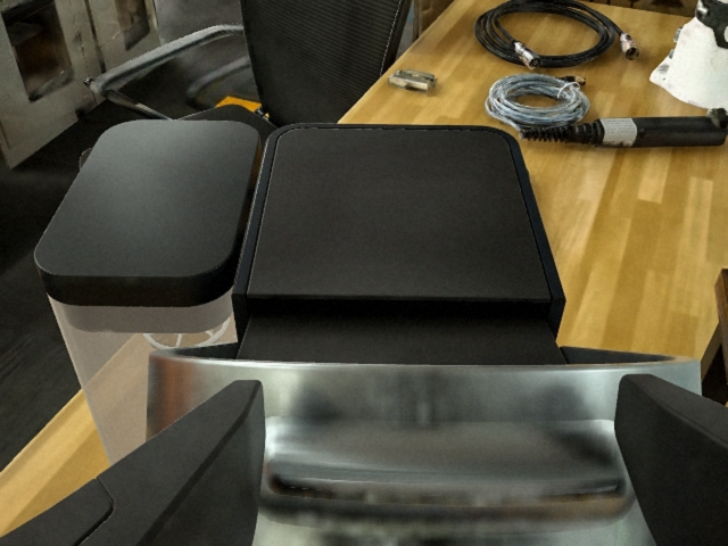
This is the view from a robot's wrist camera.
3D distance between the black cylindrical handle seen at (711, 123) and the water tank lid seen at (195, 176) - 81.8 centimetres.
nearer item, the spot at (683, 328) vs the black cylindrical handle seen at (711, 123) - The spot at (683, 328).
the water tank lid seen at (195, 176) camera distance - 31.6 centimetres.
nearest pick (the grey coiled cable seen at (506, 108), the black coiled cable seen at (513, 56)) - The grey coiled cable.
